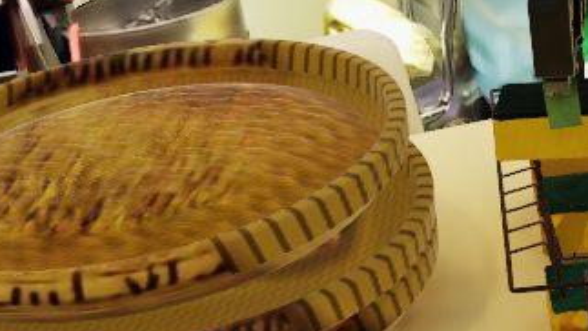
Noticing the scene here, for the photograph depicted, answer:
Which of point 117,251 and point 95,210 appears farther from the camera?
point 95,210

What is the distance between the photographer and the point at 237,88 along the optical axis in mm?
1072

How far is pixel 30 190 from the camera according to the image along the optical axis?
924 millimetres

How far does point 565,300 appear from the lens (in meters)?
0.825

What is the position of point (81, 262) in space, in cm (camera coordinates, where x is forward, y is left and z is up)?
(81.9, 13.9, -6.4)

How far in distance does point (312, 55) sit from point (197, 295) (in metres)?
0.335

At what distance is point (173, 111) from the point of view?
1023 mm

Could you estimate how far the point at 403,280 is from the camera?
0.865 metres

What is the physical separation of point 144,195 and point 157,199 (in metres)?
0.013

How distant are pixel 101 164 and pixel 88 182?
3.0 centimetres

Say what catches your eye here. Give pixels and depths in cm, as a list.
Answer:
- woven tray [374, 320]: 84.1 cm

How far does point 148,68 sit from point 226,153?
231 mm

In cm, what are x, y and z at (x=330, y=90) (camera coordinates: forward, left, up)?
(106.0, -3.1, 6.3)

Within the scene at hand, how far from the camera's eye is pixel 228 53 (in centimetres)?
111.2

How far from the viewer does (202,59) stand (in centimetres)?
112.1

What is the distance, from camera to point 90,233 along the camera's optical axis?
0.847m
